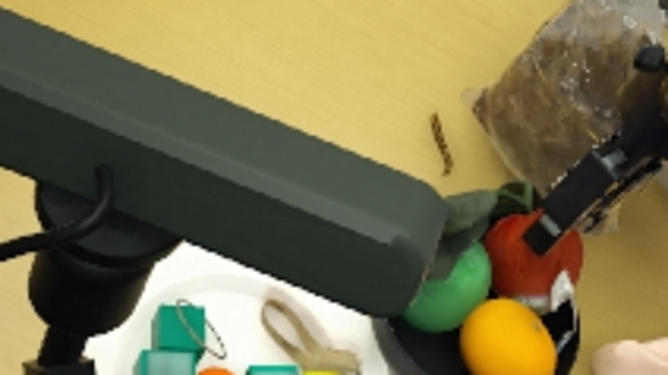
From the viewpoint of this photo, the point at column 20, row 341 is 751 mm away.
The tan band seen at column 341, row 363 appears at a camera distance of 798 mm.
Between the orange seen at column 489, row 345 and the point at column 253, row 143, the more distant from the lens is the orange seen at column 489, row 345.
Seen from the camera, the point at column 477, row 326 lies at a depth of 788 mm.
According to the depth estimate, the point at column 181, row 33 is 950 mm from the camera.
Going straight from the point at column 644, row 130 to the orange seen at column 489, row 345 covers 192 mm.
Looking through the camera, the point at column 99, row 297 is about 327 mm away.
